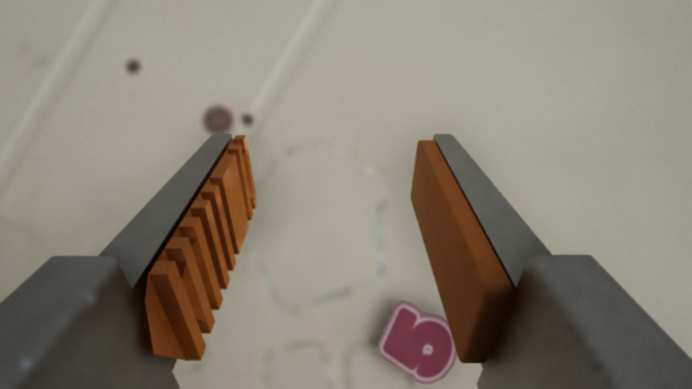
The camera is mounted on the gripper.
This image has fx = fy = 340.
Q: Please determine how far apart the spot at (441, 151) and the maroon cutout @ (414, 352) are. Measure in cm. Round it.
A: Roughly 7cm.
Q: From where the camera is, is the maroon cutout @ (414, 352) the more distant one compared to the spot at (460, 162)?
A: Yes.
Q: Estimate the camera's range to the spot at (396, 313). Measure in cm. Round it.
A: I'd say 11cm.
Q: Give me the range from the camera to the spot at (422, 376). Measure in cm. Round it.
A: Estimated at 11cm.
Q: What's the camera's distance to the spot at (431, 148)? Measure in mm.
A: Its depth is about 64mm.
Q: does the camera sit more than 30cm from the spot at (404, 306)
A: No.
